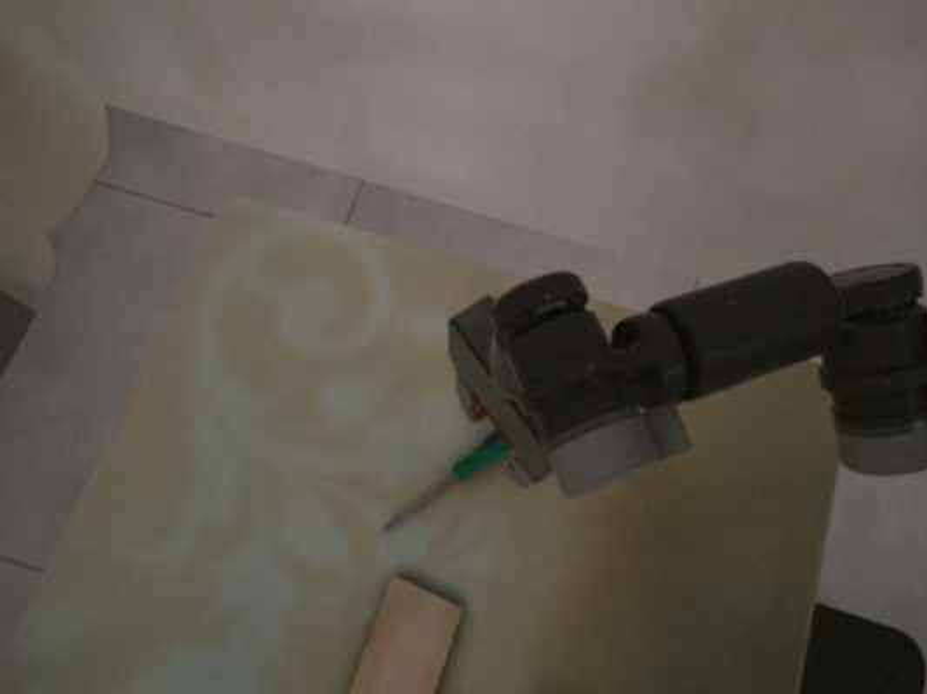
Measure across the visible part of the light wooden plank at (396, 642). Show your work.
Actual size ~ 8.2 cm
Edges: (370, 633), (445, 660)
Size in the image = sqrt((445 - 370)**2 + (660 - 633)**2) = 80 px
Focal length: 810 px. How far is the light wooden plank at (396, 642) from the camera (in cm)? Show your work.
Depth = focal length * actual size / size in the image = 810 * 8.2 / 80 = 83.0 cm
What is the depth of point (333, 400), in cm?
93.9
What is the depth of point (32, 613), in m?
0.849
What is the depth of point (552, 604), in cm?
88.2
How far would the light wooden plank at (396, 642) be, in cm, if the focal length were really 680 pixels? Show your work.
Depth = focal length * actual size / size in the image = 680 * 8.2 / 80 = 69.7 cm
